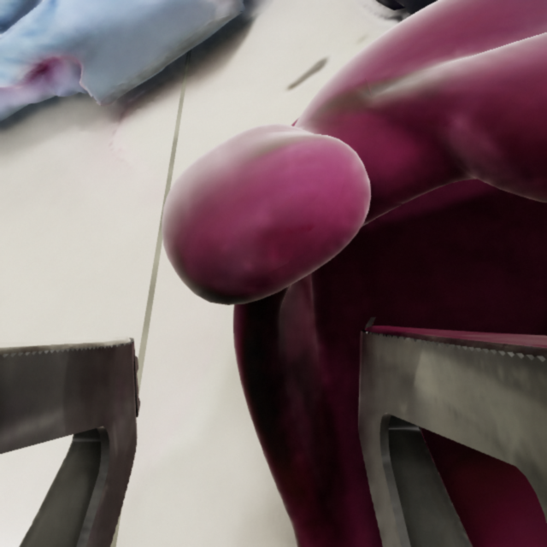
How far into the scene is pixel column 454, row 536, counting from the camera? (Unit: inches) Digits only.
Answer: 2.7
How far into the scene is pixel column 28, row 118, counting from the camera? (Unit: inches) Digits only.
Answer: 12.2
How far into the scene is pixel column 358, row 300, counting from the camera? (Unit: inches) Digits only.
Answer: 4.7
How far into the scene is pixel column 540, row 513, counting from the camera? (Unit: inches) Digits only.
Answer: 3.2
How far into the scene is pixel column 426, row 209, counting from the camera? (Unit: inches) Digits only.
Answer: 5.0
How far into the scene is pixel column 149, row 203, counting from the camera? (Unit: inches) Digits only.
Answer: 8.2
